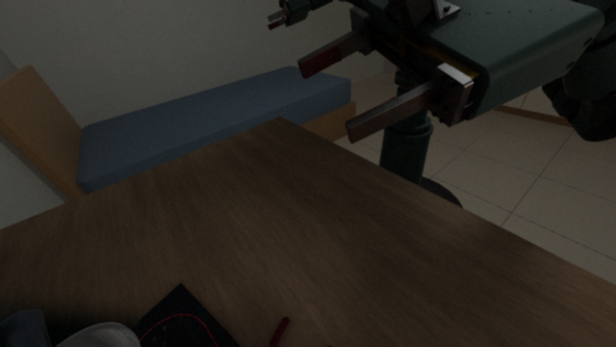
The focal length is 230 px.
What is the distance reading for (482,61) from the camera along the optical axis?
13.9 cm

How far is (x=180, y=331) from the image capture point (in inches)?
11.01

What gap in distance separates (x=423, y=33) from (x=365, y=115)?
0.077 m

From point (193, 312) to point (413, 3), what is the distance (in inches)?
15.31

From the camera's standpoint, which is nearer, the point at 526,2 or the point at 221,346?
the point at 526,2

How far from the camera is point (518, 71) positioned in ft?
0.454

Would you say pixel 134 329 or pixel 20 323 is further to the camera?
pixel 134 329

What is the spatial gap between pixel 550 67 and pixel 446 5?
0.266ft

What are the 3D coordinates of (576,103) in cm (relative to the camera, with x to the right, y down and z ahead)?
(44.6, -11.6, 38.2)

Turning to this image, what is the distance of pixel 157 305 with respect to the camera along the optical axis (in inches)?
12.10

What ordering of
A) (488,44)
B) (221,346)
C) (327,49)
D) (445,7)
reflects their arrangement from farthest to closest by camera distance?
(221,346) > (327,49) > (445,7) > (488,44)

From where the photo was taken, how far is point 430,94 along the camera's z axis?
160mm

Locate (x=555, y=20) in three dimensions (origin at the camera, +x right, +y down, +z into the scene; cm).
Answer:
(14.9, -9.2, 13.8)

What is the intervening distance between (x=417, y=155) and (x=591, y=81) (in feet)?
1.585

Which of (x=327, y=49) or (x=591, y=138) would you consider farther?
(x=591, y=138)

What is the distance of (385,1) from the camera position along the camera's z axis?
20.2 cm

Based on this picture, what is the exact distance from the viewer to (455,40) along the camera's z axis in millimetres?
153

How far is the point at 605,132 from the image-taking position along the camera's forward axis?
0.360 meters

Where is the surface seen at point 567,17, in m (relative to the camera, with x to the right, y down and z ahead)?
(0.154, -0.093, 0.137)

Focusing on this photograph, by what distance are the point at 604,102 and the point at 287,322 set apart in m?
0.526

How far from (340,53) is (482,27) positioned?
4.30 inches

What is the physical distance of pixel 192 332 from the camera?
0.910 ft

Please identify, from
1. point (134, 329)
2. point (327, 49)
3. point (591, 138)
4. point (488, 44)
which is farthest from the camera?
point (591, 138)
